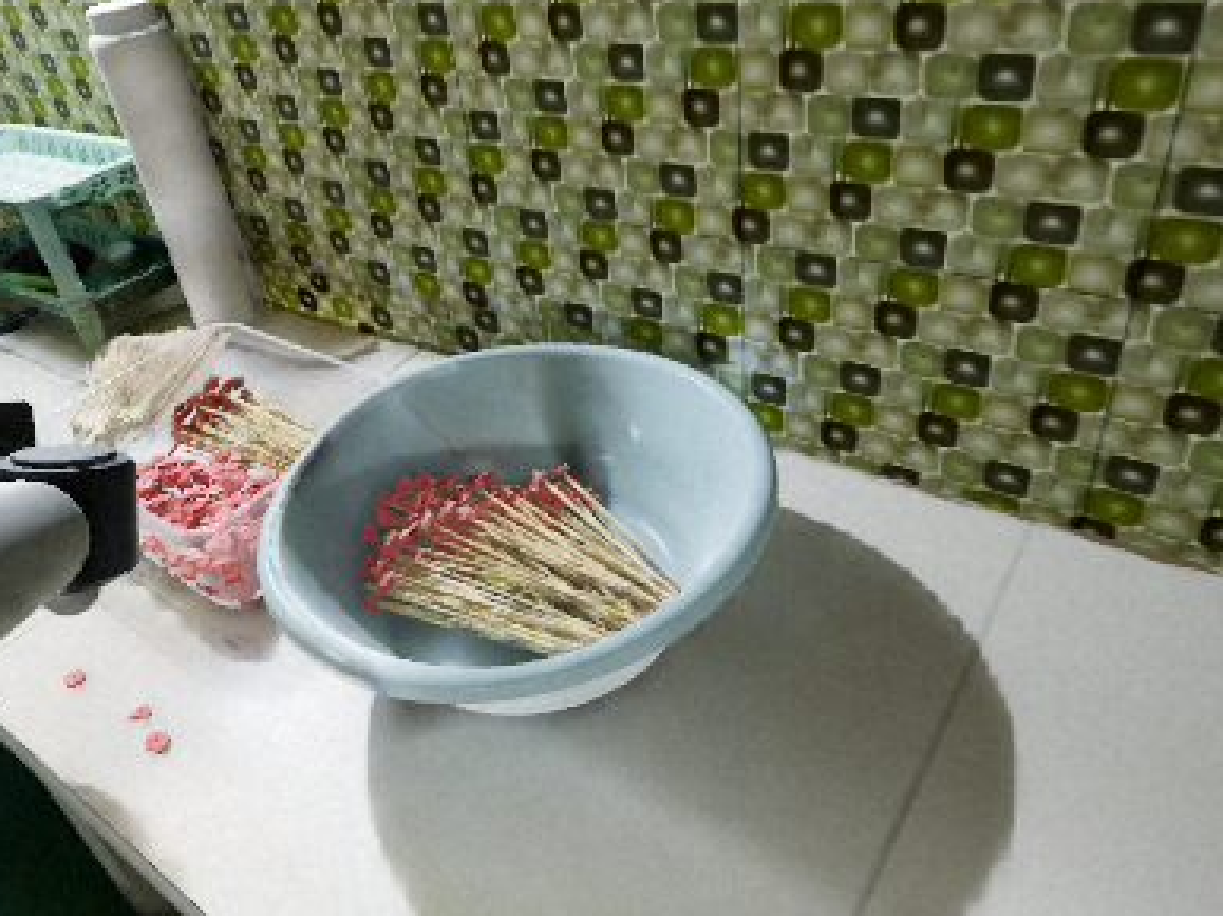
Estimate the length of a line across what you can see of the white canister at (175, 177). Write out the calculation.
Real size ~ 7.6 cm
Opposite edges: (146, 188), (215, 164)
Size in pixels = sqrt((215 - 146)**2 + (188 - 164)**2) = 73 px
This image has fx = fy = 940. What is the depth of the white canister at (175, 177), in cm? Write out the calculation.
Distance = focal length * real size / size in pixels = 940 * 7.6 / 73 = 97.9 cm
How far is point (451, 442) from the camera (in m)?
0.747
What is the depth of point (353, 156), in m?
0.905
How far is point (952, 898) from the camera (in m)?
0.466
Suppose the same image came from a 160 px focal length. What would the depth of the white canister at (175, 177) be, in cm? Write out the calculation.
Distance = focal length * real size / size in pixels = 160 * 7.6 / 73 = 16.7 cm
